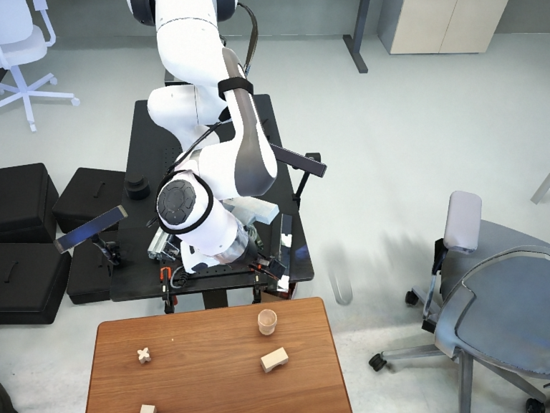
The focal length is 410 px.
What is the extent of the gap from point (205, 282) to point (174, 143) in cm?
66.1

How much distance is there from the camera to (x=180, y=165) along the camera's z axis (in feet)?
2.252

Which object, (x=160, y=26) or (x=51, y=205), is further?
(x=51, y=205)

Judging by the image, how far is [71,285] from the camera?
1842 millimetres

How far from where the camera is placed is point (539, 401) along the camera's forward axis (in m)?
1.629

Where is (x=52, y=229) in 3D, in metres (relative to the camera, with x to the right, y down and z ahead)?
(-1.147, 0.120, 2.121)

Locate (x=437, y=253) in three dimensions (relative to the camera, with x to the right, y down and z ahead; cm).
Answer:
(63.7, 18.4, 161.5)

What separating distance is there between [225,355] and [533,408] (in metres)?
1.372

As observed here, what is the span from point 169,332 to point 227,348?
0.514ft

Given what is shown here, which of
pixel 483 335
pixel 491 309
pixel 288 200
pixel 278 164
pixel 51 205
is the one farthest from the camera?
pixel 51 205

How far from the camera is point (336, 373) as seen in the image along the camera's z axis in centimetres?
100.5

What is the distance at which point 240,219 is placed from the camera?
0.775m

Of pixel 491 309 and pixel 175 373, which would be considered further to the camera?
pixel 491 309

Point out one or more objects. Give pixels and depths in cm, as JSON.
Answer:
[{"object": "light wood goblet", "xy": [269, 318], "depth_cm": 105.6}, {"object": "grey chair", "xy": [499, 329], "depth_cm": 117.9}, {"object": "black stepped cylinder", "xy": [142, 185], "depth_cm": 140.3}]

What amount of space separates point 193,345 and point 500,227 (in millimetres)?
1261

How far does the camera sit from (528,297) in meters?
1.008

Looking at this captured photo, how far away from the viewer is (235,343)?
104.5 centimetres

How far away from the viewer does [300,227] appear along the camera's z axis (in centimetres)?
136.9
